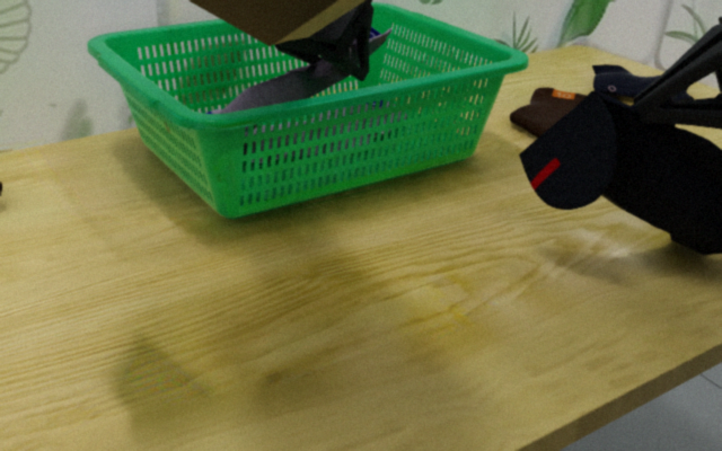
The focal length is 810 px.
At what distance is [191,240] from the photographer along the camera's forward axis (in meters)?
0.662

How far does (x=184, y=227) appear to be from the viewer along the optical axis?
0.682 m

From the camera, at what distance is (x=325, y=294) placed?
0.595 meters

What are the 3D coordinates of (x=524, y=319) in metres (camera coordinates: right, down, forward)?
(0.116, 0.067, 0.573)

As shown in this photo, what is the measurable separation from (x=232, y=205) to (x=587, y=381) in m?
0.322

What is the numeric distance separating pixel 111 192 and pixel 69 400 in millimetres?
292

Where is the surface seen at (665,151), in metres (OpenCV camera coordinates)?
(0.224, -0.055, 0.596)

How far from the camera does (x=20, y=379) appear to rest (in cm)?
50.1

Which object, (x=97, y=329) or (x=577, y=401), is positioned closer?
(x=577, y=401)

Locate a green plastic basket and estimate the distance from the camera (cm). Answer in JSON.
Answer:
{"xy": [178, 127], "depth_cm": 67.1}

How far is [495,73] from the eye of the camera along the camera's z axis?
0.734 metres

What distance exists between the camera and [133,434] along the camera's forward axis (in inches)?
18.14

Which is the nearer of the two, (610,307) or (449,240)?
(610,307)

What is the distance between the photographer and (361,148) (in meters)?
0.720

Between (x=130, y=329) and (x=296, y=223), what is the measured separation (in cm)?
18.9

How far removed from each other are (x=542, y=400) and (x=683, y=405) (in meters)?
1.275

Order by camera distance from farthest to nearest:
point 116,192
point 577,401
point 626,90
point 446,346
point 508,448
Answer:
point 626,90, point 116,192, point 446,346, point 577,401, point 508,448

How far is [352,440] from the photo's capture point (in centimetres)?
46.1
